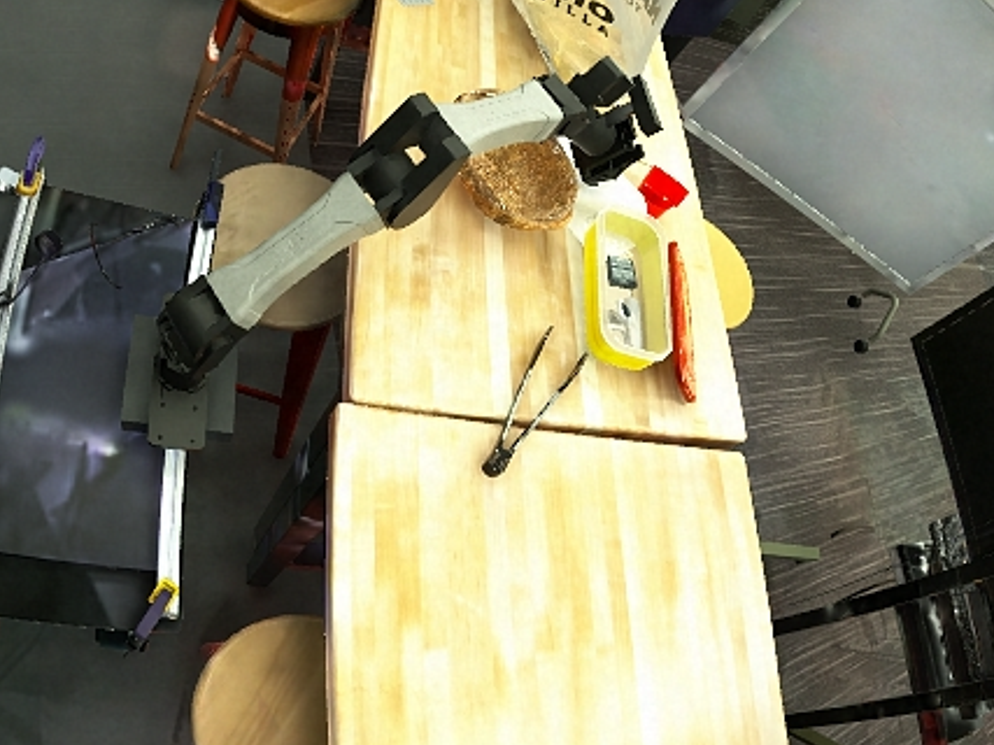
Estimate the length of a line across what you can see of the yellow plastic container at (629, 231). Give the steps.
Actual size: about 12.7 cm
Edges: (584, 286), (670, 286)
Size in pixels = 670 - 584 = 86 px
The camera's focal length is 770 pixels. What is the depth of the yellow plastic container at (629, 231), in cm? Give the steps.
Depth = focal length * actual size / size in pixels = 770 * 12.7 / 86 = 113.7 cm
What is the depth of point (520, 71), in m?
1.25
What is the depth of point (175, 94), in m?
1.94
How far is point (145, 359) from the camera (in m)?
0.82
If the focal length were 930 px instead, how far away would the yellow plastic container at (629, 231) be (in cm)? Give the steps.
Depth = focal length * actual size / size in pixels = 930 * 12.7 / 86 = 137.3 cm
